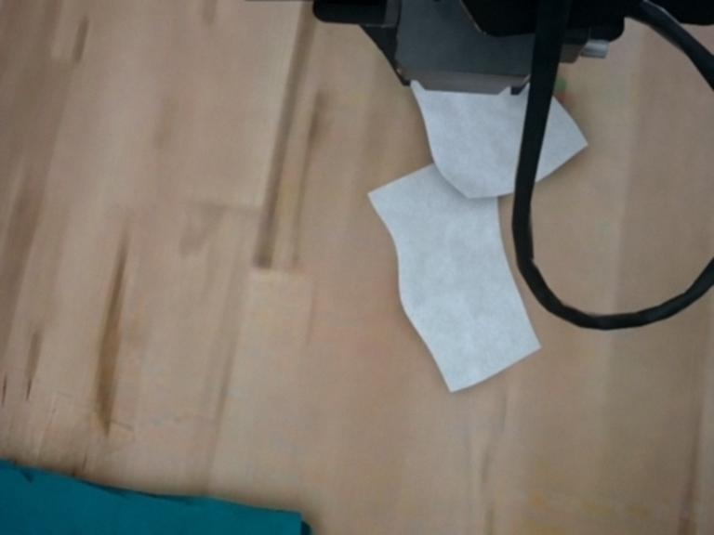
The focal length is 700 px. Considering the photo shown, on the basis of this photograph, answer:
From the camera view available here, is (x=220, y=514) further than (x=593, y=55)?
Yes

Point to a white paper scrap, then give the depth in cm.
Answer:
(473,342), 33.0 cm

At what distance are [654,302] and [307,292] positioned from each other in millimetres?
166

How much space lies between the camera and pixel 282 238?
0.352 meters

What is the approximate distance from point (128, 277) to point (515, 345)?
196 mm

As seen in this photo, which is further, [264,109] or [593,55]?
[264,109]

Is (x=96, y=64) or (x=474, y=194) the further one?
(x=96, y=64)

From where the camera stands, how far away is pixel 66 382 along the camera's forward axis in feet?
1.151

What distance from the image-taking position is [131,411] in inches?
13.58

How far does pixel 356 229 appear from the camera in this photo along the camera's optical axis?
1.143ft

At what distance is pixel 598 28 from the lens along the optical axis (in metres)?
0.258

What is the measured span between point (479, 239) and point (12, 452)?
0.836ft

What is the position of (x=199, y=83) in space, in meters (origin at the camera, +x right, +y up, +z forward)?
(-0.084, 0.098, 0.371)

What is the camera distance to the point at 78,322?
355mm

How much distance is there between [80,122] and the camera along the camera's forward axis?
374 millimetres

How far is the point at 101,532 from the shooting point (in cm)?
32.3

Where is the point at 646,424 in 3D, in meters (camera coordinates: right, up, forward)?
(0.133, -0.072, 0.319)

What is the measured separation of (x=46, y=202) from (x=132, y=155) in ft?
0.170
